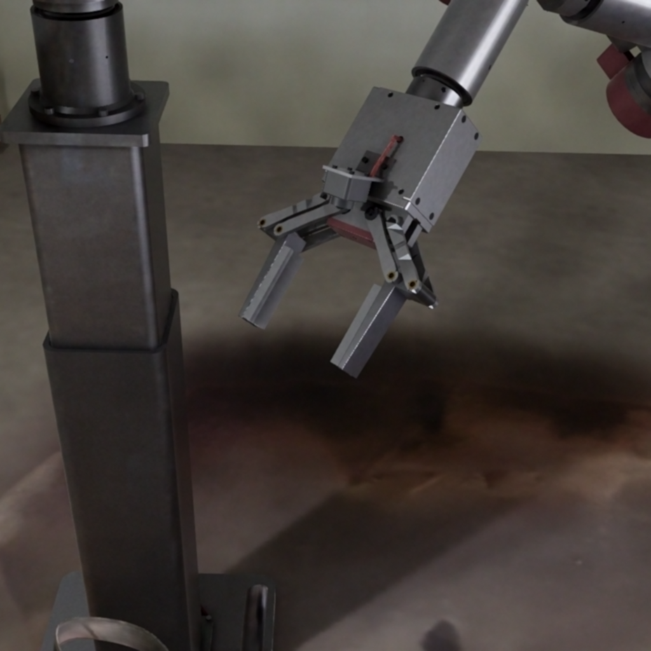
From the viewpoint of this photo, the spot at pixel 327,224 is 69.2 cm away.
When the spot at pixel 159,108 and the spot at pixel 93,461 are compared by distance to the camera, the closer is the spot at pixel 159,108.
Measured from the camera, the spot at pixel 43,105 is 109.2 cm away.
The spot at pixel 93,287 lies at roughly 118.4 cm from the camera.
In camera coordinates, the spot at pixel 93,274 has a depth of 117.4 cm.
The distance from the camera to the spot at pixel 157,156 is 119.9 cm.
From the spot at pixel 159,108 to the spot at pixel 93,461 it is 51.2 cm.
